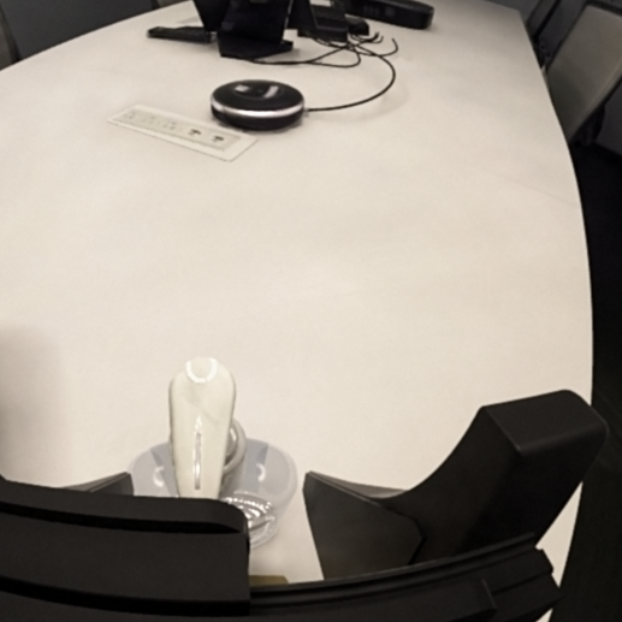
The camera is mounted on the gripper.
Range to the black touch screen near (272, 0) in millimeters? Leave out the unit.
649
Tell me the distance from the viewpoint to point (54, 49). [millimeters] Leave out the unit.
765
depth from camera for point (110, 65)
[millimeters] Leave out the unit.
693
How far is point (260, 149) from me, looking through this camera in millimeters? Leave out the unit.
518
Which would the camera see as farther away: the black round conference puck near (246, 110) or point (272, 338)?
black round conference puck near (246, 110)
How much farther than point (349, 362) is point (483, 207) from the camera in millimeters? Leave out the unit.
161
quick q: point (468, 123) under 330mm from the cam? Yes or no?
no
